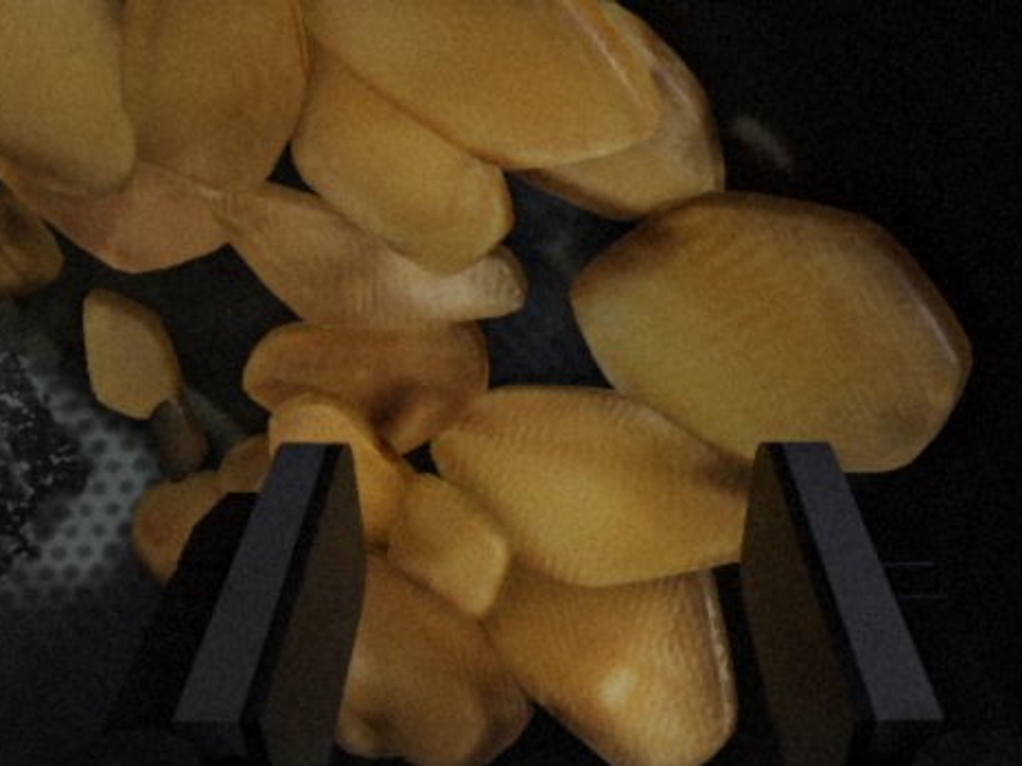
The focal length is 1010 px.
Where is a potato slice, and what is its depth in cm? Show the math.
Position in the image: (125, 362)
Edges: (115, 293), (146, 417)
Span in pixels = sqrt((146 - 115)**2 + (417 - 293)**2) = 128 px
Physical span ~ 3.2 cm
Distance = focal length * physical span / span in pixels = 1010 * 3.2 / 128 = 25.2 cm
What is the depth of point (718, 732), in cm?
21.6
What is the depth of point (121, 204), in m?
0.21
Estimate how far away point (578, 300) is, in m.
0.20
